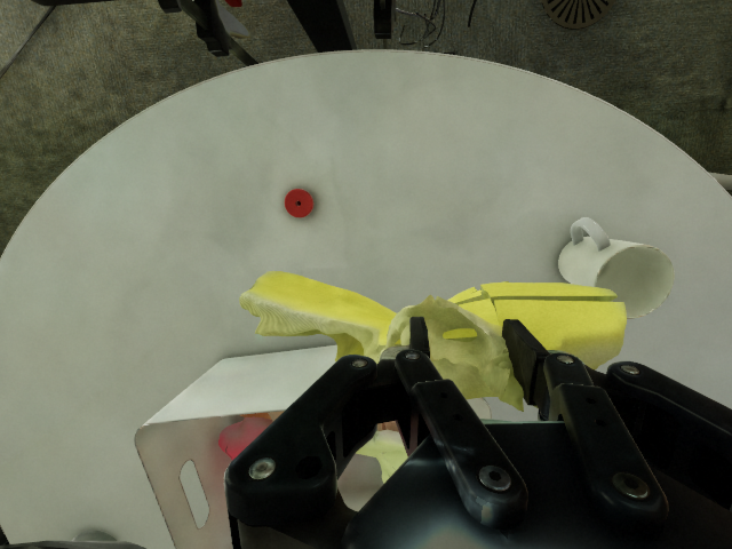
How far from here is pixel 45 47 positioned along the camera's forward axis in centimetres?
113.2

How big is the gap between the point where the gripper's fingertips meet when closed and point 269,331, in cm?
13.1

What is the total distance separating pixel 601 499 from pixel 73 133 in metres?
1.592

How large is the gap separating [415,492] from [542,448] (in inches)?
1.33

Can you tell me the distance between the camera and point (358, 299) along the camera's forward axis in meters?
0.280

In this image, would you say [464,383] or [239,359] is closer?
[464,383]

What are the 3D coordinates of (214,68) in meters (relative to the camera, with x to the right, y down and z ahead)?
(-0.464, -0.638, 1.101)

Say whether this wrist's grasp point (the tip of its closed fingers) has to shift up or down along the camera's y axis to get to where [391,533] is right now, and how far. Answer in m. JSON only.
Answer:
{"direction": "down", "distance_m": 0.018}

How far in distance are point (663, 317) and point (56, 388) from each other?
91.6 cm

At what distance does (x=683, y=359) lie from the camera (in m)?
0.474

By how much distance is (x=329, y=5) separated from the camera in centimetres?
58.8

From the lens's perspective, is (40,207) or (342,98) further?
(40,207)

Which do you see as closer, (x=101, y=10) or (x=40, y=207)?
(x=40, y=207)

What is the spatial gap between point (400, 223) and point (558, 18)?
98.8 cm

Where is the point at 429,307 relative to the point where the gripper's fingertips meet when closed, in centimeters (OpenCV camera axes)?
(-1.4, -1.2, 1.1)

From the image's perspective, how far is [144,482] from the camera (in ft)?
2.020

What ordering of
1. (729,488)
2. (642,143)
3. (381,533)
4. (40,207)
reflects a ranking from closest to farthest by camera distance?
(381,533)
(729,488)
(642,143)
(40,207)

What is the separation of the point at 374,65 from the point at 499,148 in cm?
18.0

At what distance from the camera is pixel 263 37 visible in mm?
1065

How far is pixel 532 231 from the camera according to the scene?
1.464 feet

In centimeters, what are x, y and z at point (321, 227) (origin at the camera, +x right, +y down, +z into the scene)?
(-5.8, -6.4, 47.0)

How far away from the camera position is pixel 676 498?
0.067 metres

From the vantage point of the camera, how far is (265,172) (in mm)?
458

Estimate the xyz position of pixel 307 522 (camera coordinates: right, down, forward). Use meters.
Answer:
(-0.012, 0.050, 0.071)

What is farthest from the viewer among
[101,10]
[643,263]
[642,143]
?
[101,10]

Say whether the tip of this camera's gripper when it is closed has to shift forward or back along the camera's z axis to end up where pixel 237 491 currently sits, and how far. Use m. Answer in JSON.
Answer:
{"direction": "back", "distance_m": 0.094}

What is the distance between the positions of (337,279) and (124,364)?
36.2 centimetres
